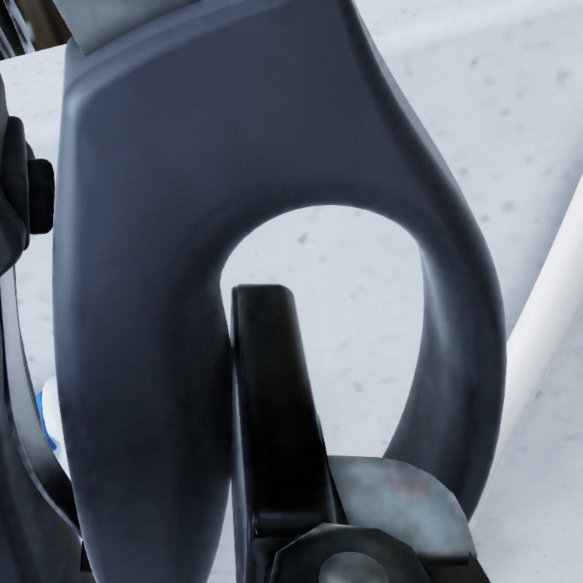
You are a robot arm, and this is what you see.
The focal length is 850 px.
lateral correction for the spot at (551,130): right
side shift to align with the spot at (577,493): right 15 cm
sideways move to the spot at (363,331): right 6 cm
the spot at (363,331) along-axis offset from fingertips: 10 cm
